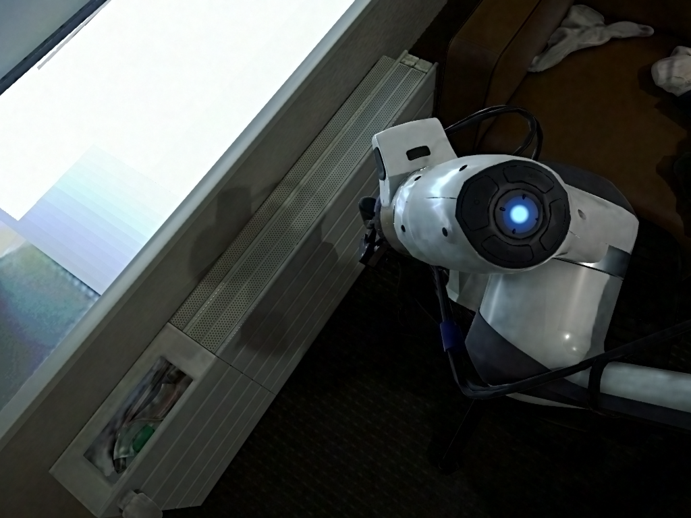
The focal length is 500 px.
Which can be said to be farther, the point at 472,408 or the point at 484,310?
the point at 472,408

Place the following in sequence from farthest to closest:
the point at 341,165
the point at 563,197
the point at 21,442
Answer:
the point at 341,165, the point at 21,442, the point at 563,197

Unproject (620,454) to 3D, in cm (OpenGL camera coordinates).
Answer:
(71.0, -50.6, -130.1)

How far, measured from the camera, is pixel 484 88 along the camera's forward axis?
1.056 meters

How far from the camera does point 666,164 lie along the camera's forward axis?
3.694ft

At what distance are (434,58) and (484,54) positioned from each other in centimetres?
49.5

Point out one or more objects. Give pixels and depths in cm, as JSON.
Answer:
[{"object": "white cloth", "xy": [592, 32], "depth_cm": 127.9}]

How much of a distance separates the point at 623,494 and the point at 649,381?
1.093m

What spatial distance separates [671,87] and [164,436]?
1287mm

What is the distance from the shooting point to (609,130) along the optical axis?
1.177 metres

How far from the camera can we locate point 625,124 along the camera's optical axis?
3.871ft

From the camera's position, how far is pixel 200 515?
1331 mm

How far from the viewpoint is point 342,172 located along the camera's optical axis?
1.013 m

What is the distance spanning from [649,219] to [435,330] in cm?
54.5

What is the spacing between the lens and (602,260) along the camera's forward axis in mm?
362

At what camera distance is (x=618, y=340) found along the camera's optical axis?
141.7cm

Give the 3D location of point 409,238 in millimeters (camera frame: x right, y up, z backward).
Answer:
(53, 17, -418)

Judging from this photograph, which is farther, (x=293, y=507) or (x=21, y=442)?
(x=293, y=507)
